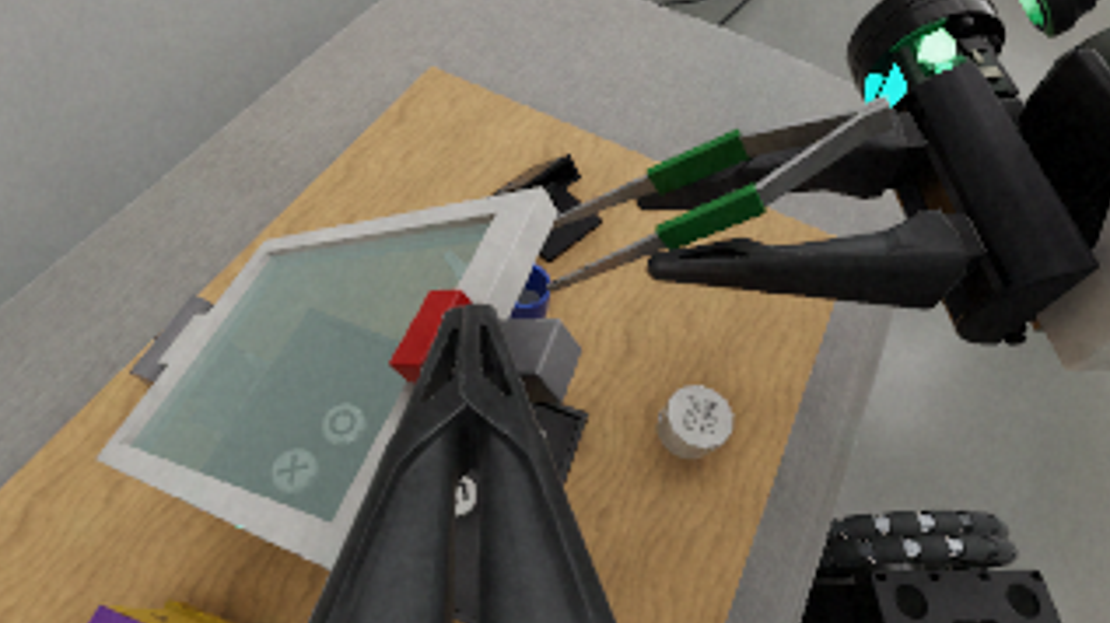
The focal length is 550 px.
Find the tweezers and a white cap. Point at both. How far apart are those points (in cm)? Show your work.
Tweezers: at (849, 127), depth ≈ 13.7 cm
White cap: at (695, 414), depth ≈ 27.2 cm
Gap in the image plane ≈ 9.0 cm
Depth gap = 27.2 − 13.7 = 13.5 cm
Total distance = √(gap in the image plane² + depth gap²) = √(9.0² + 13.5²) = 16.2 cm
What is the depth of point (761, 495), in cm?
27.5
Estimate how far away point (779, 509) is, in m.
0.321
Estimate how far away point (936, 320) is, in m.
0.803
